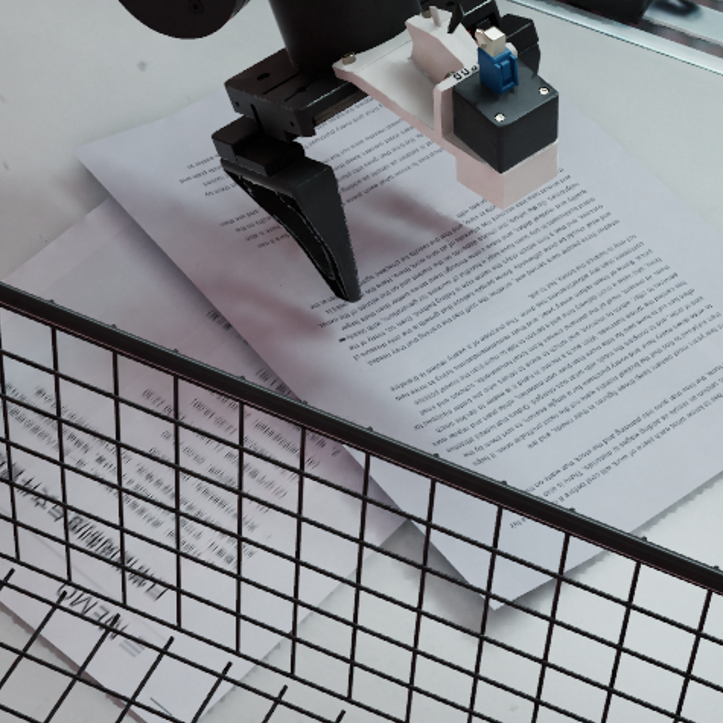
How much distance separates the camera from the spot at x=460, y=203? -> Around 39.5 inches.
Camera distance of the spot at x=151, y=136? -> Around 40.2 inches.
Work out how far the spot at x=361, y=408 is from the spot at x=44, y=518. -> Around 5.3 inches.
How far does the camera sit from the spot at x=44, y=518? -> Around 35.4 inches.
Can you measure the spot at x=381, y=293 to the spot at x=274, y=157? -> Around 4.0 inches.
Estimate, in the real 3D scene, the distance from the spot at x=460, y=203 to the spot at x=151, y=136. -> Around 5.6 inches.
